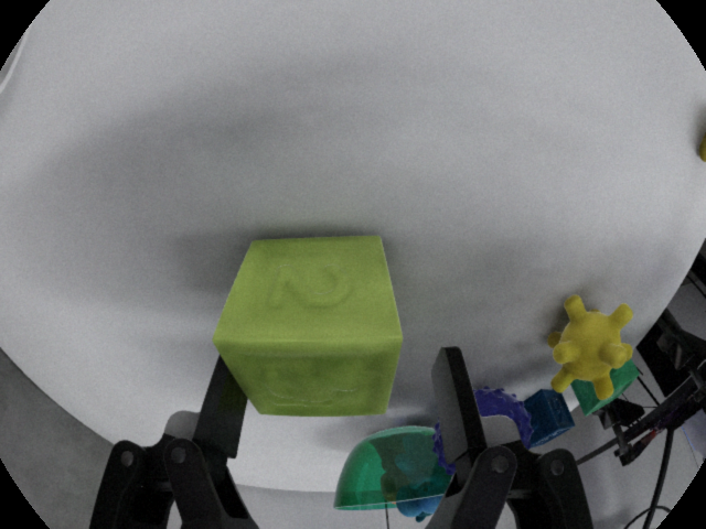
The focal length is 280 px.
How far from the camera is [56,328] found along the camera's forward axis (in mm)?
159

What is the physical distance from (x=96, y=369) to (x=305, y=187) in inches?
12.60

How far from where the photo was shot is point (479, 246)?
0.392 ft

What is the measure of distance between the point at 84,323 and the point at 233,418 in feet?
0.65

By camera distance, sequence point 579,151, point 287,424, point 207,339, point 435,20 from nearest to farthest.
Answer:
point 435,20 < point 579,151 < point 207,339 < point 287,424

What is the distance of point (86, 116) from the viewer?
0.07 meters

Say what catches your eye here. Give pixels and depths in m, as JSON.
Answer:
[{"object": "light green cube", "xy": [284, 335], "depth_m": 0.072}, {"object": "yellow microbe toy", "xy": [586, 332], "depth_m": 0.127}]

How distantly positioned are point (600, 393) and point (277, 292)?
7.88 inches

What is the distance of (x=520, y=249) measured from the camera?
0.399ft

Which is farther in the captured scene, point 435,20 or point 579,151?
point 579,151

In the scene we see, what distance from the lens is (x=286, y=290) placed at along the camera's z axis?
0.09m

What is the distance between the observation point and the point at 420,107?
0.08 metres

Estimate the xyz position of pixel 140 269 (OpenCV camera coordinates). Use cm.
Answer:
(-11.5, 0.3, 12.0)

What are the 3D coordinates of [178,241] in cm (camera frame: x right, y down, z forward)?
(-8.2, -1.1, 11.2)

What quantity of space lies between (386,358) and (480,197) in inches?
2.97

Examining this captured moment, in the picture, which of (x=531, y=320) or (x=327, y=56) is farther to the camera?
(x=531, y=320)

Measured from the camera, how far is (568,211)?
0.354ft

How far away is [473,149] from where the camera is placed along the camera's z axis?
0.09 metres
